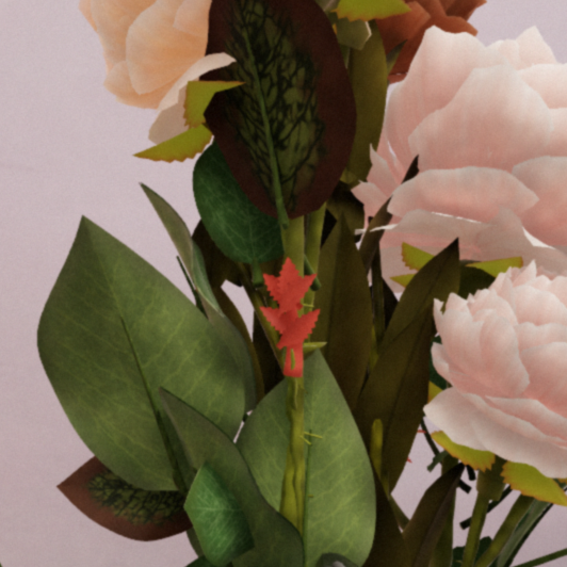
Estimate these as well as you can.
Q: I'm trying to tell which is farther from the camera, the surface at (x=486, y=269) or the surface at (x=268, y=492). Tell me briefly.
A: The surface at (x=486, y=269), I'd say.
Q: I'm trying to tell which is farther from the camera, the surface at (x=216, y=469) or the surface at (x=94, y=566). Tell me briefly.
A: The surface at (x=94, y=566), I'd say.
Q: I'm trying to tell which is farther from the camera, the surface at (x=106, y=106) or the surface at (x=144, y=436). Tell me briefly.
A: The surface at (x=106, y=106), I'd say.
